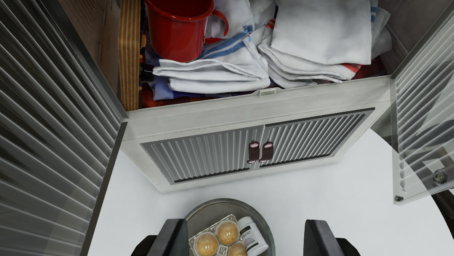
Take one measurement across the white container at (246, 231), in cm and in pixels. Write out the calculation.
Real size ≈ 7.5 cm
Endpoints: (239, 219), (259, 253)
Size in pixels = sqrt((259 - 239)^2 + (253 - 219)^2) = 39 px
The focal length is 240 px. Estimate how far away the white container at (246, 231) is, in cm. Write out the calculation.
Depth = focal length * real size / size in pixels = 240 * 7.5 / 39 = 46.2 cm
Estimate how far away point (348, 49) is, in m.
0.336
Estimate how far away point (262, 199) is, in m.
0.580
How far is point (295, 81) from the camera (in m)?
0.352
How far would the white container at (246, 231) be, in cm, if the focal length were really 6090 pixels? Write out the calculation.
Depth = focal length * real size / size in pixels = 6090 * 7.5 / 39 = 1171.2 cm
